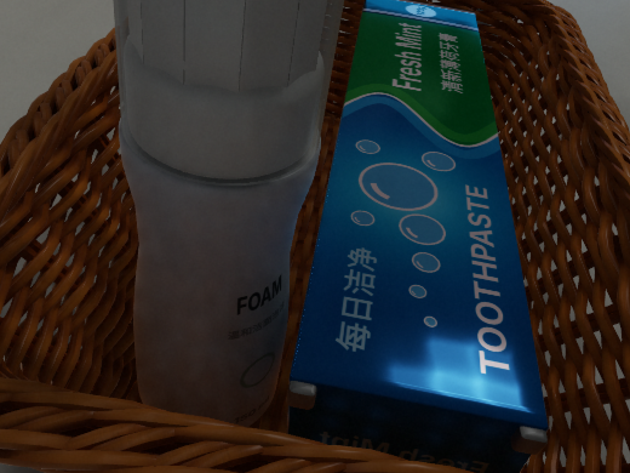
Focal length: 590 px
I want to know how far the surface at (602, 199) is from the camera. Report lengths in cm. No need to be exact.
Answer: 20 cm, roughly.
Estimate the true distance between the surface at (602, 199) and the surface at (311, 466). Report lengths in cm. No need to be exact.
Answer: That's roughly 15 cm.
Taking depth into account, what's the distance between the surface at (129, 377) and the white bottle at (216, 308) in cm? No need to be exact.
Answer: Estimated: 7 cm.
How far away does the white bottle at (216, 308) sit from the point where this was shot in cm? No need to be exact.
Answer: Estimated at 14 cm.
